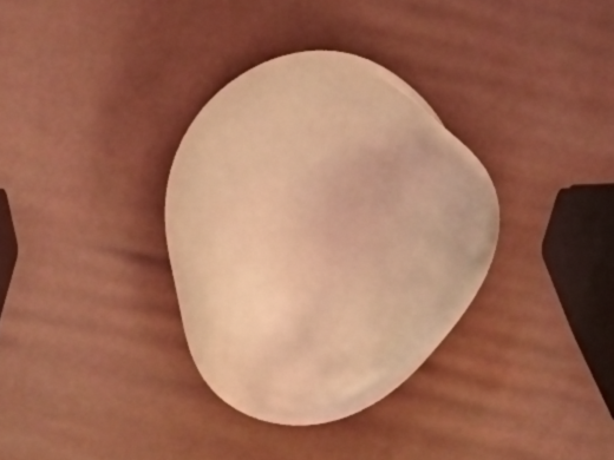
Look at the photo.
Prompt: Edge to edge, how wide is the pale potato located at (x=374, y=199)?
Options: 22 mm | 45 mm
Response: 45 mm

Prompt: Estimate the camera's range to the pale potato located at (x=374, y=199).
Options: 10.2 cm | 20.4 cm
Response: 10.2 cm

